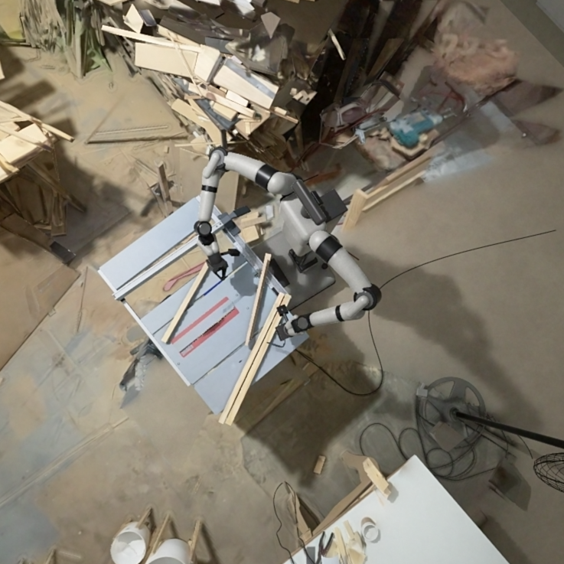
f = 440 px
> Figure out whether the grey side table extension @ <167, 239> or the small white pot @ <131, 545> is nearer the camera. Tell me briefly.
The grey side table extension sits closer.
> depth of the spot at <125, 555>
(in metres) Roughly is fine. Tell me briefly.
I'd estimate 2.5 m.
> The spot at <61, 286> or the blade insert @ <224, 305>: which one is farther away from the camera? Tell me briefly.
The spot at <61, 286> lies farther out.
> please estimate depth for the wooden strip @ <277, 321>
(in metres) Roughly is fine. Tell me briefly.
That's 2.0 m.
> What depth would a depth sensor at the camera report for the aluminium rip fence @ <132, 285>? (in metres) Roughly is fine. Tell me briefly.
Estimated at 2.0 m.
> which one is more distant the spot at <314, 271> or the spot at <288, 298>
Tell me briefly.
The spot at <314, 271> is deeper.
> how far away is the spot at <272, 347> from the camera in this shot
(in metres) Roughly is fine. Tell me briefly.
I'd say 2.0 m.
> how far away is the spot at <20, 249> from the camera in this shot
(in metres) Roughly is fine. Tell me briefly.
Looks like 2.5 m.
